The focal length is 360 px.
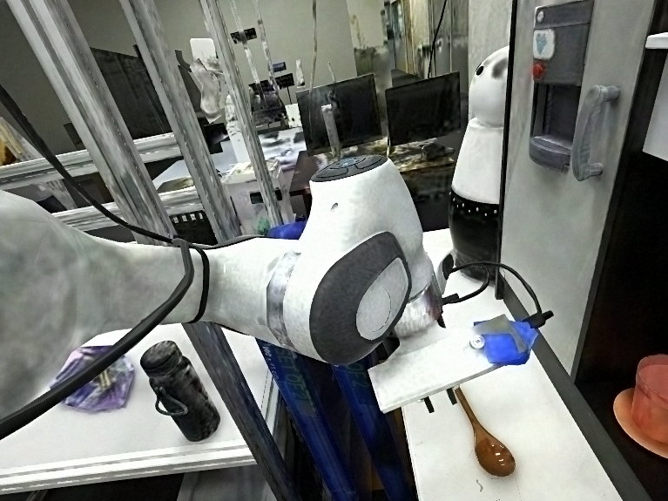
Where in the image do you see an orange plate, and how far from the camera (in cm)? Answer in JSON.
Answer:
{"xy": [635, 433], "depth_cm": 43.9}

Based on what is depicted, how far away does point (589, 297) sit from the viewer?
0.445m

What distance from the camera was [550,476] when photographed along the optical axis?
492 mm

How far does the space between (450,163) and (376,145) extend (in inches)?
24.94

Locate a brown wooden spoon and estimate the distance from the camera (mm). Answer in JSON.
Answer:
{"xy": [491, 462], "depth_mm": 515}

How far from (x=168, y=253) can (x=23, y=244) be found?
5.69 inches

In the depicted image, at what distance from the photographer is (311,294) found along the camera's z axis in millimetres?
244

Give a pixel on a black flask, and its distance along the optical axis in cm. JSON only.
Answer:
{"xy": [186, 387], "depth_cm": 71.1}

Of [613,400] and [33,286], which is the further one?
[613,400]

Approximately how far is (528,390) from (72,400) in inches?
42.45

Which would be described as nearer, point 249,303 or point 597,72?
point 249,303

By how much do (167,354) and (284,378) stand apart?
25.3cm

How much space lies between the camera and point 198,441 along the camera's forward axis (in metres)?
0.775

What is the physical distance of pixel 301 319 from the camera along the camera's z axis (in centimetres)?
24.7

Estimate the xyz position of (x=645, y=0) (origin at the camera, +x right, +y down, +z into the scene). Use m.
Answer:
(0.263, -0.211, 0.301)

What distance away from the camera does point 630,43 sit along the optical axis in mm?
323

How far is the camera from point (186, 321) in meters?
0.294

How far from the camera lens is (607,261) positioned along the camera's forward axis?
40.6 cm

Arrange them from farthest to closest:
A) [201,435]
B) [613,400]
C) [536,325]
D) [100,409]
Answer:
[100,409], [201,435], [613,400], [536,325]

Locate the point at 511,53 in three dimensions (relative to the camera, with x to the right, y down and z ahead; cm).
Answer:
(27.8, -30.8, 55.7)
